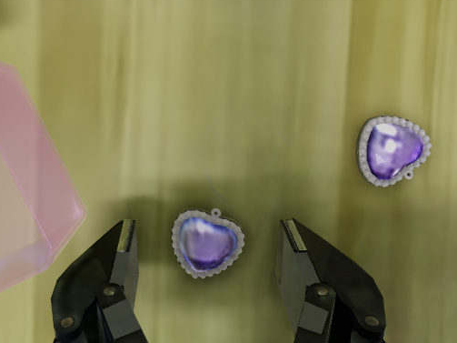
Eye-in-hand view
For the fingers to point straight at the spot at <409, 174>, how much horizontal and vertical travel is needed? Measure in millimetres. Use a full sentence.
Answer: To line the gripper up with the spot at <409, 174>, it should move 94 mm to the right and 21 mm up.
gripper has to go right for the spot at <124, 36>? (Y/N)
Answer: N
side-to-side offset of the purple pendant seen at <201, 244> from fingertips
Measure in millimetres. Use a full sentence.
Answer: Seen from the wrist camera, the purple pendant seen at <201, 244> is offset from the fingertips by 2 mm to the left.
What is the separation between the fingertips and the spot at <124, 30>? Measure in millimetres. Use a full sentence.
Answer: The gap between the jaw tips and the spot at <124, 30> is about 100 mm.
State the up/down offset of the purple pendant seen at <201, 244> from the gripper's pointing line in the gripper's frame. Measure in millimetres. Use a full sentence.
Answer: From the hand camera's perspective, the purple pendant seen at <201, 244> is offset from the gripper centerline by 5 mm down.
What's the vertical misalignment between the gripper heading and the spot at <124, 36>, seen in the wrist cam? Measure in millimetres. Use a full sentence.
Answer: Viewed through the wrist-mounted camera, the spot at <124, 36> is displaced vertically from the gripper's boresight by 81 mm up.
Report the distance the purple pendant seen at <201, 244> lies ahead of the fingertips along the gripper's heading. Measure in millimetres. Use a full sentence.
Answer: Along the gripper's pointing direction, the purple pendant seen at <201, 244> lies ahead of the fingertips by 7 mm.
